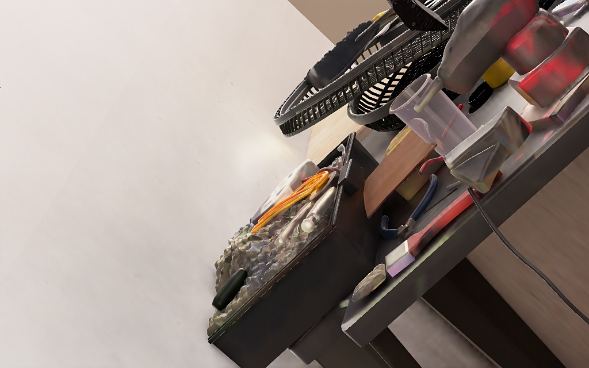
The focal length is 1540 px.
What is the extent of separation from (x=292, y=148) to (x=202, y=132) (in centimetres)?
30.8

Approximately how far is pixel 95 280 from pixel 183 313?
15.1 centimetres

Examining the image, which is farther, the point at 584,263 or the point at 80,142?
the point at 584,263

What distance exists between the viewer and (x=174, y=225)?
2042 mm

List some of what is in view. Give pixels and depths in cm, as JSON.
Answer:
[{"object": "red paintbrush", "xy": [406, 251], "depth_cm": 172.3}, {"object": "brown rectangular sheet", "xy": [386, 182], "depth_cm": 191.1}]

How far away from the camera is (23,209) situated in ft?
5.76

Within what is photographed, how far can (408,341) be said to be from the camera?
7.848ft

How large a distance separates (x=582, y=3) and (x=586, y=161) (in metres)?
0.57

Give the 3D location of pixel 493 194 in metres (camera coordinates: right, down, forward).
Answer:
(0.218, 0.012, 1.689)

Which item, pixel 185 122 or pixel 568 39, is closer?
pixel 568 39

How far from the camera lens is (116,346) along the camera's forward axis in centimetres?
168.6

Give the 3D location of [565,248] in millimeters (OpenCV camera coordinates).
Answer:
(441, 105, 2513)

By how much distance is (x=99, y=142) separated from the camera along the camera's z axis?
205.4 centimetres

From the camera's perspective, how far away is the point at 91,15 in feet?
7.81

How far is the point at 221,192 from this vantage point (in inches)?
88.80

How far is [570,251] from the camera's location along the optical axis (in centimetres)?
251.4

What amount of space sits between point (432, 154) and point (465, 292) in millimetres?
519

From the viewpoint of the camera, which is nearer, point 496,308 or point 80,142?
point 80,142
